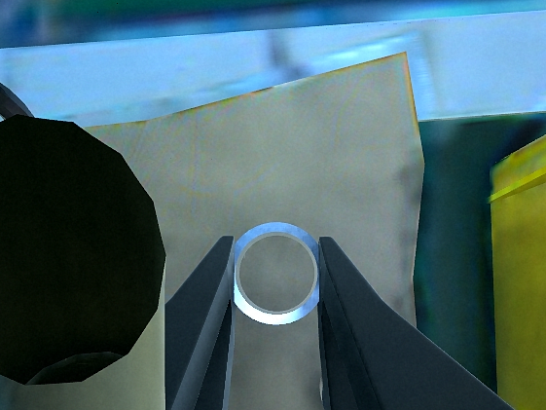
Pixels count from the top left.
depth order the surface at <245, 87> vs the ring near <258, 231> - farther:
The surface at <245, 87>.
depth order the surface at <327, 185> vs the surface at <221, 409> - farther:
The surface at <327, 185>.
depth order the surface at <397, 147> vs the surface at <153, 15> - farther:
The surface at <153, 15>.
depth order the surface at <348, 284> vs the surface at <308, 72> - farther:
The surface at <308, 72>.
the ring near <258, 231> to the surface at <245, 87> straight line:
8 centimeters.
the surface at <308, 72> ↔ the surface at <397, 147> distance:
4 centimeters.
